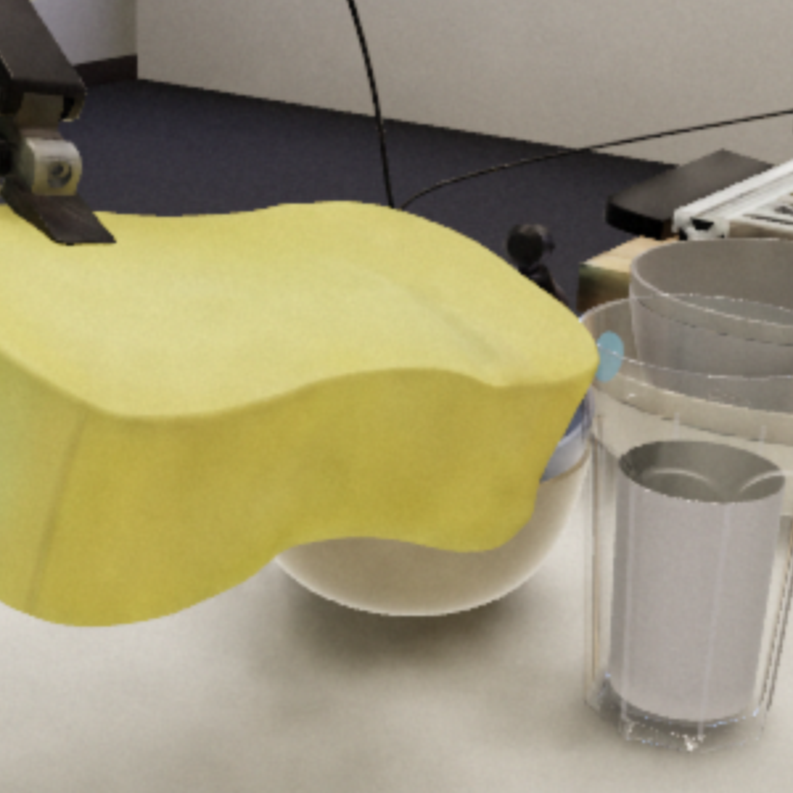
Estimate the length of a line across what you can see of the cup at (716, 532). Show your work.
Actual size ≈ 16.4 cm
Edges: (716, 296), (716, 747)
Size in the image = 747 - 296 = 451 px
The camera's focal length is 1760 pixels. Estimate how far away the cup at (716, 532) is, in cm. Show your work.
Distance from the camera = focal length * actual size / size in the image = 1760 * 16.4 / 451 = 64.0 cm
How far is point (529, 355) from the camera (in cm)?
54.7
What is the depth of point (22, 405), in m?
0.45
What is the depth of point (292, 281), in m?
0.53
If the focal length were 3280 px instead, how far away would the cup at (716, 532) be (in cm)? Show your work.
Distance from the camera = focal length * actual size / size in the image = 3280 * 16.4 / 451 = 119.3 cm
